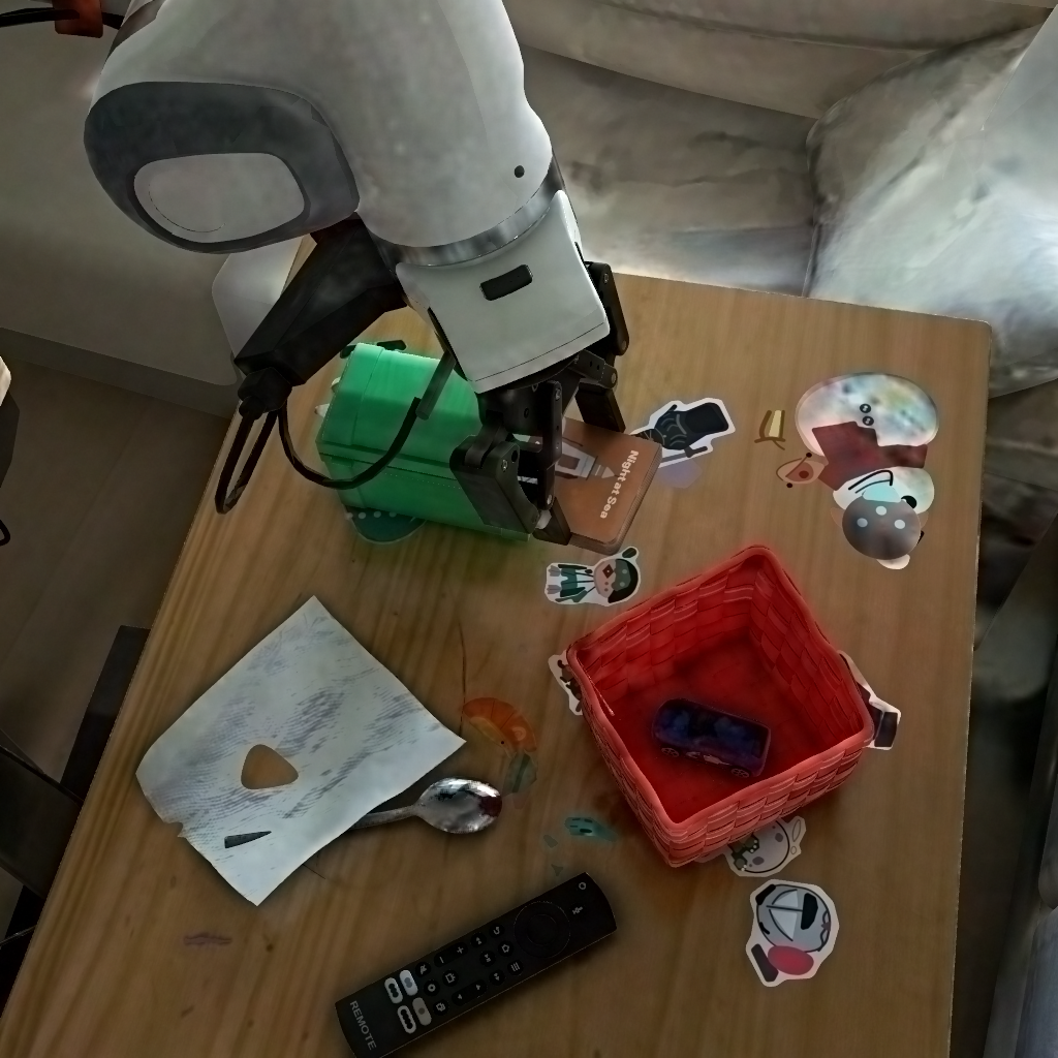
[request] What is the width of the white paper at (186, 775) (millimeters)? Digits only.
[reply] 154
